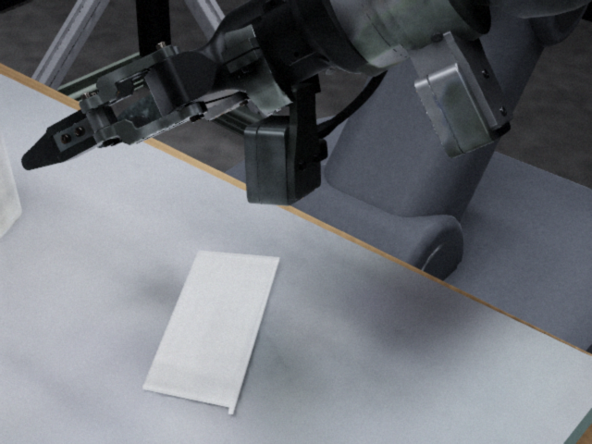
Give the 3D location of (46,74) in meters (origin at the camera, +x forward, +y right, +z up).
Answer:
(2.005, -0.464, 0.275)

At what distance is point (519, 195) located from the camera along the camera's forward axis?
1.426 m

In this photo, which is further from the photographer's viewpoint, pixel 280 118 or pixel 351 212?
pixel 351 212

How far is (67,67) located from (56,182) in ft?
4.321

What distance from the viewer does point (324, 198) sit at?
4.164 feet

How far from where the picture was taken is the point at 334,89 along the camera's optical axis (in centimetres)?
222.1

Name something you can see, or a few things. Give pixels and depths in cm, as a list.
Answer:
- plastic divider (220, 285): 67.2 cm

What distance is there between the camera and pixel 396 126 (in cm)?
125.8

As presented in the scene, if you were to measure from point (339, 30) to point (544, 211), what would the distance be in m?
0.942

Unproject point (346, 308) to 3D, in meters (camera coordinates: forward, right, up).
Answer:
(0.661, 0.031, -0.053)

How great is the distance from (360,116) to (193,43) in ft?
3.809

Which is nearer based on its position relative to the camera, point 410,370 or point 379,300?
point 410,370

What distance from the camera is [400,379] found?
2.005 feet

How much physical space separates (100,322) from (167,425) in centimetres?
9.6

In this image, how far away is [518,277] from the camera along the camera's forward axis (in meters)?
1.286

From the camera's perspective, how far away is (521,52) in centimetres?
124.6

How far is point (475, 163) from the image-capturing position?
1260 millimetres

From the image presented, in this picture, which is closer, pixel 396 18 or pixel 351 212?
pixel 396 18
